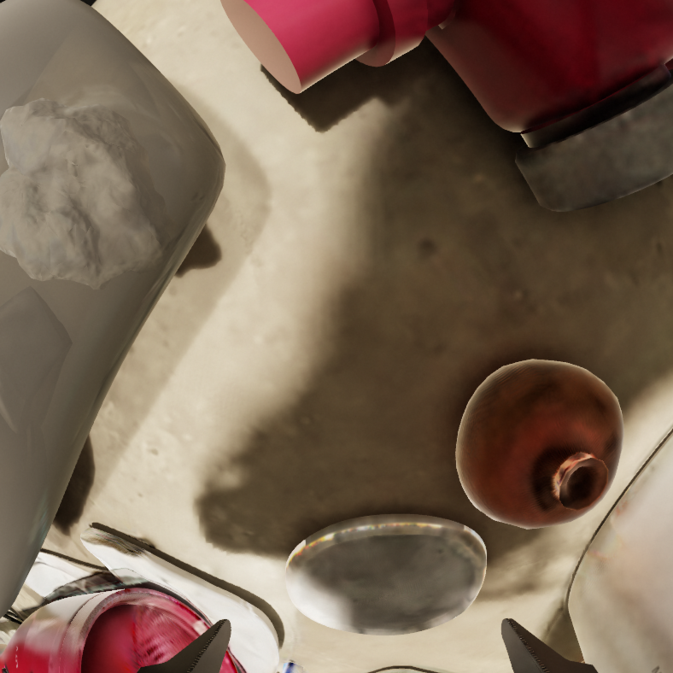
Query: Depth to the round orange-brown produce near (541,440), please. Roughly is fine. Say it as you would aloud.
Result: Three inches.
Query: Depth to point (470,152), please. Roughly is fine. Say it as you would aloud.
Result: Four inches.
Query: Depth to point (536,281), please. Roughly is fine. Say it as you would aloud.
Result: Four inches.
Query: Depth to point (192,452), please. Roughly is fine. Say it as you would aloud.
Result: Five inches.
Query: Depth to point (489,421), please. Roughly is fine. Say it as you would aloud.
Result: Three inches.
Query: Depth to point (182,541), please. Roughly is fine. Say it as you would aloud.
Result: Six inches.
